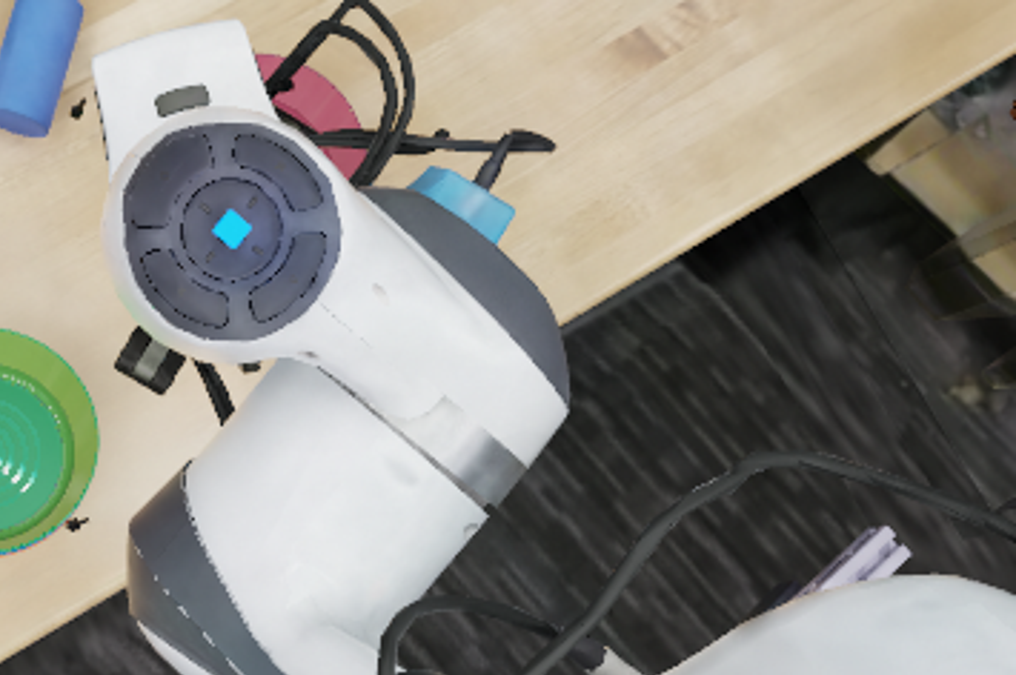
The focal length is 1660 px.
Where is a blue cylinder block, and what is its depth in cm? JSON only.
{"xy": [35, 90], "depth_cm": 91.5}
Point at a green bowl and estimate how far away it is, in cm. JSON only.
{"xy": [15, 410], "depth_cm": 90.4}
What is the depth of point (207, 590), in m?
0.552
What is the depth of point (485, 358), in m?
0.550
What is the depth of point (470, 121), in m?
0.996
